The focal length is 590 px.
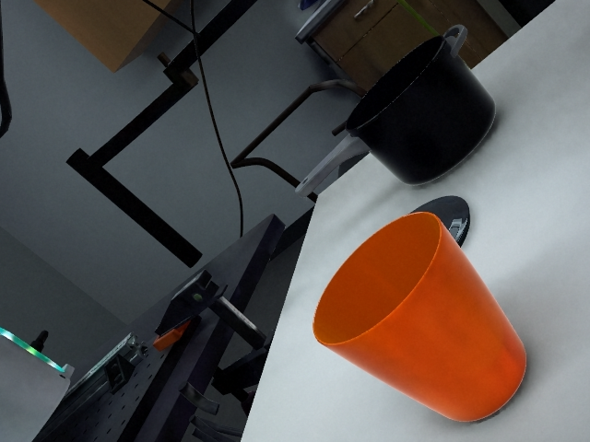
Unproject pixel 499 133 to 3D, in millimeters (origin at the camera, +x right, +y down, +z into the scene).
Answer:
(167, -72, 478)

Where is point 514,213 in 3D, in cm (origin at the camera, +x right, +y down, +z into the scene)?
(14.0, -0.5, 37.3)

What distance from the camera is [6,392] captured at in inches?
20.69

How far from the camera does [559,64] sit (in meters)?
0.484

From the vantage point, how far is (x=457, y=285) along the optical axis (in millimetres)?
242

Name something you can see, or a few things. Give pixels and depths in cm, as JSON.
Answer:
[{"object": "black pot", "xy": [446, 122], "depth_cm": 47.2}, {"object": "orange cup", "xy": [442, 343], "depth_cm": 24.0}]

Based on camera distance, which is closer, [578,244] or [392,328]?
[392,328]

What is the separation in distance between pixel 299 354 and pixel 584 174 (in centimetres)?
24.7

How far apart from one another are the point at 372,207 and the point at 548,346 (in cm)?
32.0

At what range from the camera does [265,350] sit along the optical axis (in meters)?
0.542

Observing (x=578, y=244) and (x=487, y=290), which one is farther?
(x=578, y=244)

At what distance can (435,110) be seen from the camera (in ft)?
1.537

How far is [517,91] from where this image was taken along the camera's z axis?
1.674 ft

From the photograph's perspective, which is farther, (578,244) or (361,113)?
(361,113)

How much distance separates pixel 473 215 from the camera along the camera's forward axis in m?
0.412

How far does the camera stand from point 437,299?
0.235m

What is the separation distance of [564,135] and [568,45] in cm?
14.7

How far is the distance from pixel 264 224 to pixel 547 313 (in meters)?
0.445
